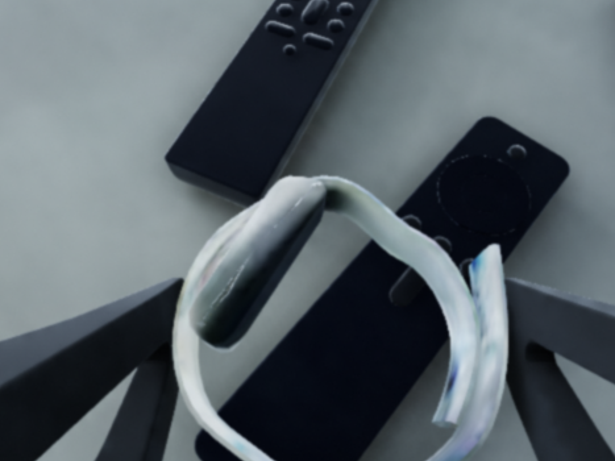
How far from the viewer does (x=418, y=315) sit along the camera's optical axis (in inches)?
5.06

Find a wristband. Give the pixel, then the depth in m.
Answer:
(224, 300), 0.085 m

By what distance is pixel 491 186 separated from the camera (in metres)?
0.147

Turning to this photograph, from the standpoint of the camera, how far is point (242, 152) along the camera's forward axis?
14.9 centimetres

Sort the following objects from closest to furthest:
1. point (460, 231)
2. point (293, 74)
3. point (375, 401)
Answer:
1. point (375, 401)
2. point (460, 231)
3. point (293, 74)

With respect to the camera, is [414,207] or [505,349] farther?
[414,207]

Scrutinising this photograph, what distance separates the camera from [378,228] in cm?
10.3

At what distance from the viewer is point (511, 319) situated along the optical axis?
3.49 inches

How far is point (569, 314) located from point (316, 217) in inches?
2.15

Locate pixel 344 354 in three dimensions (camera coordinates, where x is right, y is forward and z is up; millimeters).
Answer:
(10, 123, -36)

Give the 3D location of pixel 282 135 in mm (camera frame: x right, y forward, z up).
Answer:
(-9, 152, 34)

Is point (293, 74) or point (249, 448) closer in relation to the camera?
point (249, 448)

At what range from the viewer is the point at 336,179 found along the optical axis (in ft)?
0.329

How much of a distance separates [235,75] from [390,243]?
0.327 feet

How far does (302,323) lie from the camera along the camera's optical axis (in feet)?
0.415

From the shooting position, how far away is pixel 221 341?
84mm

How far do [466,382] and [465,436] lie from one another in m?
0.010

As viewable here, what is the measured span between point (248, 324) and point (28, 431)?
5.6 centimetres
